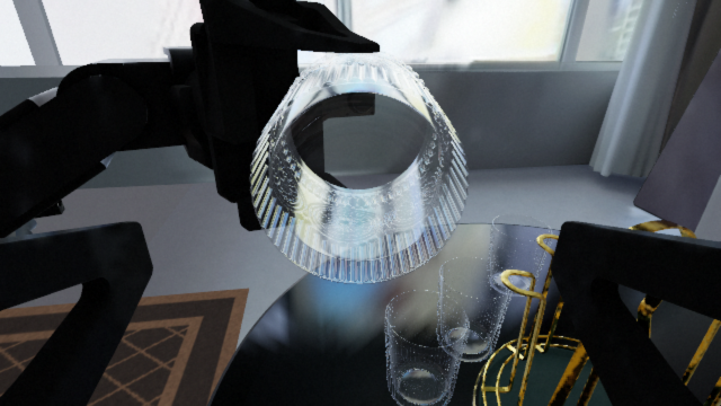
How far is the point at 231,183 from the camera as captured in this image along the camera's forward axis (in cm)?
22.8

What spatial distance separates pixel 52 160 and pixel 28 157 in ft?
0.038

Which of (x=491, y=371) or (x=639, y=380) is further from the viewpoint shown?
(x=491, y=371)

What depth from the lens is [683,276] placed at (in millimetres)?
53

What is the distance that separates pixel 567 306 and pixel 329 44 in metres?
0.126

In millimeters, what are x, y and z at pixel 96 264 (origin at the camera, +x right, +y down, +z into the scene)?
(-52, 12, 70)

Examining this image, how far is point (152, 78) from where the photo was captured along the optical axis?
24.0 cm

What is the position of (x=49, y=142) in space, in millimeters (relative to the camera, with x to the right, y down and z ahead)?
(-195, -38, 224)

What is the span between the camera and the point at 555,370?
395mm

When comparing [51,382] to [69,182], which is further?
[69,182]

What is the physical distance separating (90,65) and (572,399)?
49.8cm

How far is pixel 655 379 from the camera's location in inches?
2.46

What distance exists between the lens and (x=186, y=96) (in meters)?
0.223

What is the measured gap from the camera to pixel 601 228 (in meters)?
0.071

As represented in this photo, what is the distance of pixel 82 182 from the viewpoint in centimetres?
24.5

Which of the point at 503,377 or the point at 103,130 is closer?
the point at 103,130

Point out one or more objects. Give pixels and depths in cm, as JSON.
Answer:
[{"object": "clear glass", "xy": [362, 155], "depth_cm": 10.4}, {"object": "gold cup stand", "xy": [550, 370], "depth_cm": 39.5}]

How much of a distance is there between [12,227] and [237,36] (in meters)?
0.211
